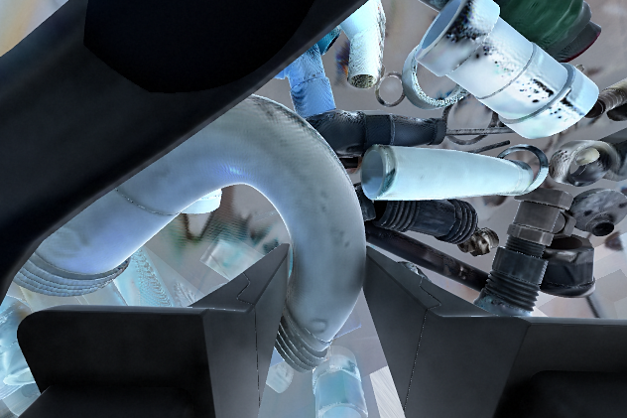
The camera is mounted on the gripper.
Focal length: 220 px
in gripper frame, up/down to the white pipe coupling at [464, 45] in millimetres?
101 mm up
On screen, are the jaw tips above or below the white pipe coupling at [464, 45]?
below
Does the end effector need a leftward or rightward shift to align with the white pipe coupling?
right
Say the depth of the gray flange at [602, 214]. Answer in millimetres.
roughly 177 mm
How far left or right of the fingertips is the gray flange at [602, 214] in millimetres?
228 mm to the right
